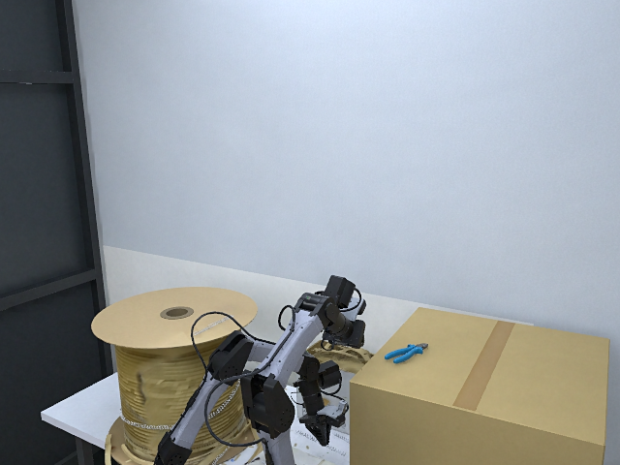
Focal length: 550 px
Input: Find the real distance, not the image one, between the spot at (44,436) and the blue handled pliers located at (414,350). Use metres.
Output: about 2.0m
Input: Is it more than 0.8m from the camera to the blue handled pliers located at (414,350)?
Output: yes
Input: How far is the spot at (67,337) from the spot at (323,324)? Use metres.
Output: about 1.8m
Input: Say the depth of the spot at (592,444). Use metres.
Output: about 1.0m
